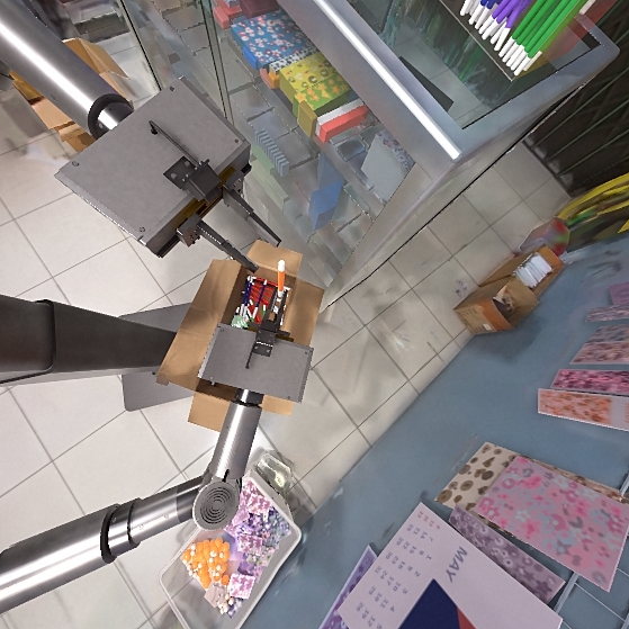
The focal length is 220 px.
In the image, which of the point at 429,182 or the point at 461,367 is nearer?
the point at 429,182

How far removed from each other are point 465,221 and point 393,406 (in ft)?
4.53

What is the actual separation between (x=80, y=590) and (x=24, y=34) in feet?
5.83

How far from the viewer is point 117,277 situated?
1.17 m

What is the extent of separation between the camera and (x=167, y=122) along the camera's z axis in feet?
0.67

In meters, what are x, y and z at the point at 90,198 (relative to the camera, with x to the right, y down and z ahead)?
(-0.192, -0.098, 0.180)

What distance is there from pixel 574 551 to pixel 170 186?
0.91 m

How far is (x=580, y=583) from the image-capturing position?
444 millimetres

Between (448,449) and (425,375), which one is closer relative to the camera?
(448,449)

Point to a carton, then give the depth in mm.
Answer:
[515,304], 1389 mm

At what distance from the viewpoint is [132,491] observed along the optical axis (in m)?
1.00

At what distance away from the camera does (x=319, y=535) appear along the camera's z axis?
96.9 cm

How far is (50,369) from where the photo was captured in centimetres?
42.9

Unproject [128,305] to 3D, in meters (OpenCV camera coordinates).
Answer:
(-1.011, -0.045, 1.150)

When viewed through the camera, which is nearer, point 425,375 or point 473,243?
point 425,375

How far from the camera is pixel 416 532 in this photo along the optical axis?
0.67m

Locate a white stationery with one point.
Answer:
(531,279)

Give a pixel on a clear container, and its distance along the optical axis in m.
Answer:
(281,485), 1.107 m

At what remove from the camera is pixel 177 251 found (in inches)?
49.17

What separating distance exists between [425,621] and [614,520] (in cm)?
44.5
